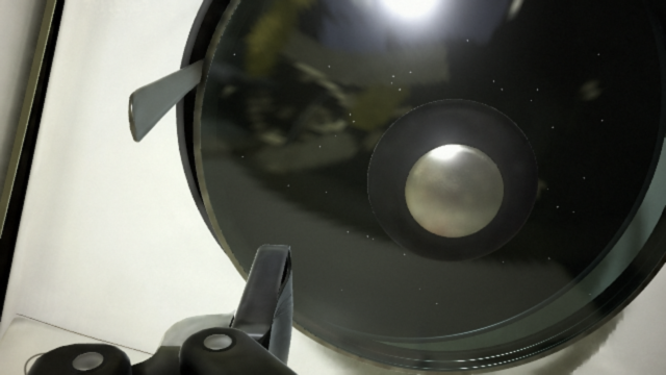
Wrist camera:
Query: The spot at 507,122 is how far from the spot at 191,114, in cm? Use a full sentence.
Result: As the crow flies, the spot at 191,114 to the spot at 507,122 is 12.8 centimetres.
Query: Please tell me the depth of the spot at 507,122 as seen from the camera. Report lengths in cm. Use a full sentence.
Result: The depth of the spot at 507,122 is 22.0 centimetres.
Query: which of the spot at 102,51 and the spot at 552,363 does the camera see from farther away
Use a full sentence.
Result: Of the spot at 102,51 and the spot at 552,363, the camera is farther from the spot at 552,363.
Query: Could you estimate how far the spot at 414,168 is from the camera, in cm? Use a full sentence.
Result: Looking through the camera, the spot at 414,168 is about 21.9 centimetres away.
Query: The spot at 209,366 vs the spot at 147,3: is the first one nearer the camera? Return a boolean.
Result: True
Query: Depth to the spot at 191,114, please. Report lengths in cm. Use a full sentence.
Result: The spot at 191,114 is at a depth of 28.6 centimetres.
